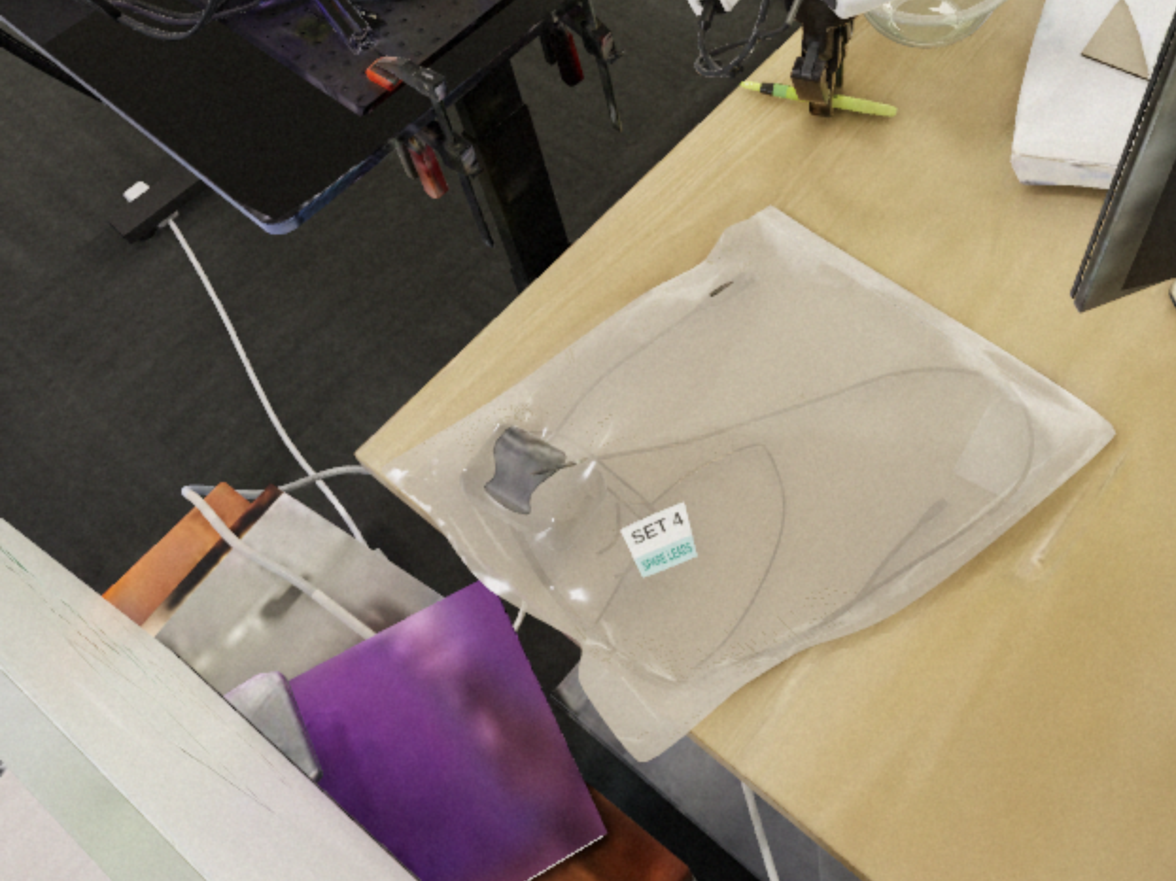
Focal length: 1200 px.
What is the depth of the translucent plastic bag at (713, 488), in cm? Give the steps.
Physical size ≈ 41.7 cm
Endpoints: (531, 614), (955, 321)
Size in pixels = √((955 - 531)² + (614 - 321)²) = 515 px
Distance = focal length · physical size / size in pixels = 1200 · 41.7 / 515 = 97.2 cm
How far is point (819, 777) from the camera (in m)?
0.814
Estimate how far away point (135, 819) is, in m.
0.258
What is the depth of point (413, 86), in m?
1.166
